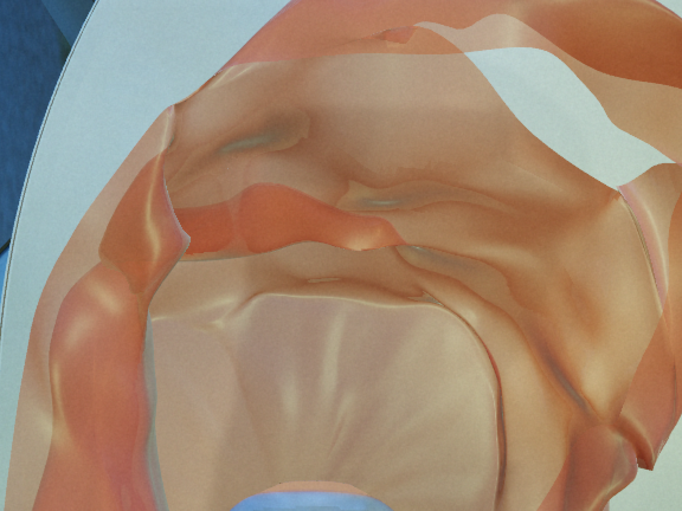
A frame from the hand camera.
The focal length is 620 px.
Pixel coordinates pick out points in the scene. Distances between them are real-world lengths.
Euclidean point x=150, y=59–point x=179, y=40	1.7 centimeters.
depth to point x=150, y=59	29.4 centimeters.
farther object (point x=155, y=98 | point x=20, y=342)	Point x=155, y=98.
point x=179, y=40 depth from viewpoint	29.8 centimeters.
camera range to point x=504, y=77	29.8 centimeters.
depth reading for point x=72, y=105	28.4 centimeters.
distance from camera to point x=78, y=45	29.5 centimeters.
